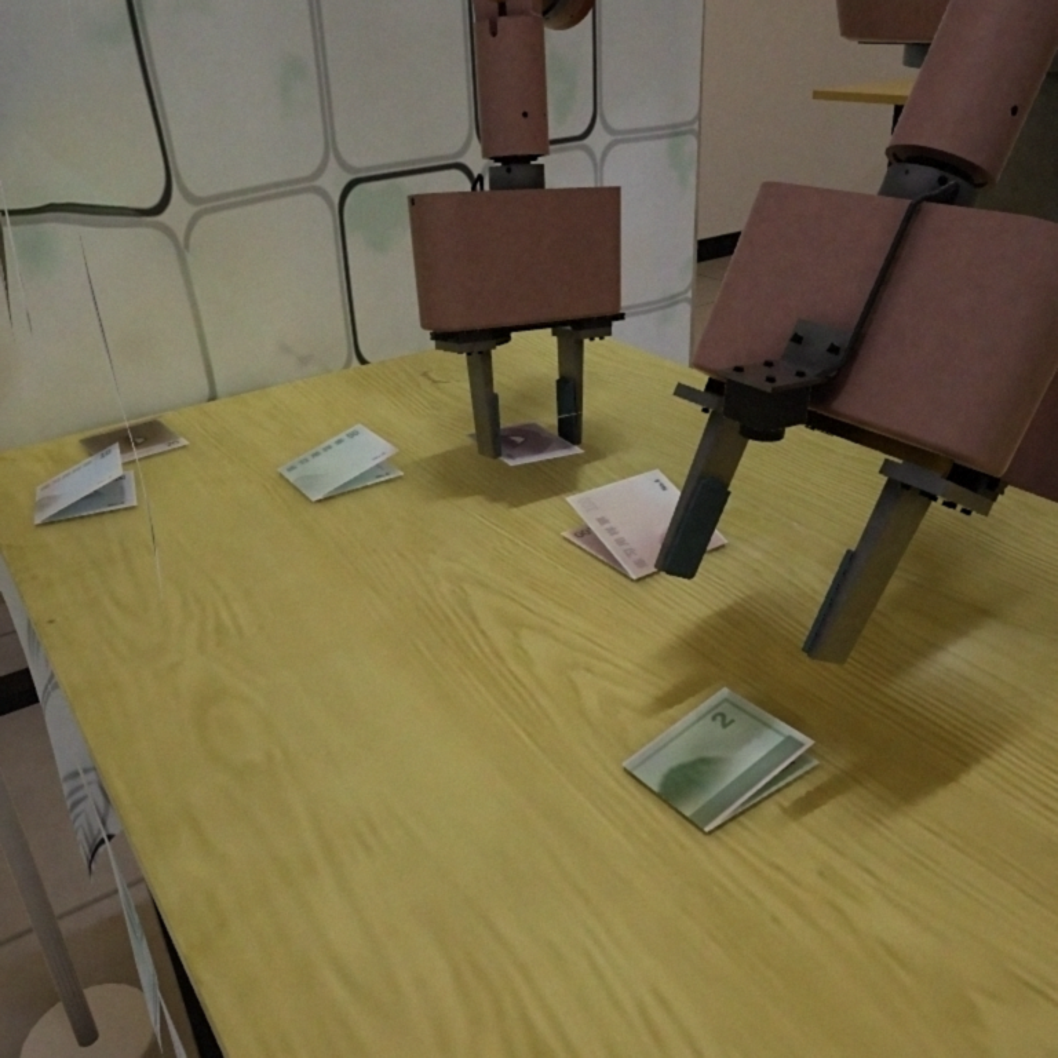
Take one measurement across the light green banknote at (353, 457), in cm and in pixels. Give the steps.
Physical size ≈ 8.3 cm
Edge pixels: (285, 477), (392, 446)
Apparent size = √((392 - 285)² + (477 - 446)²) = 111 px
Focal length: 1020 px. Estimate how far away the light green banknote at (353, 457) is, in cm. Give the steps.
Depth = focal length · physical size / apparent size = 1020 · 8.3 / 111 = 76.3 cm
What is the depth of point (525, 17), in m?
0.61
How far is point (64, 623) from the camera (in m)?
0.59
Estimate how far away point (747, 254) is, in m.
0.43
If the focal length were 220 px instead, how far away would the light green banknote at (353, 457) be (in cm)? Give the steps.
Depth = focal length · physical size / apparent size = 220 · 8.3 / 111 = 16.5 cm
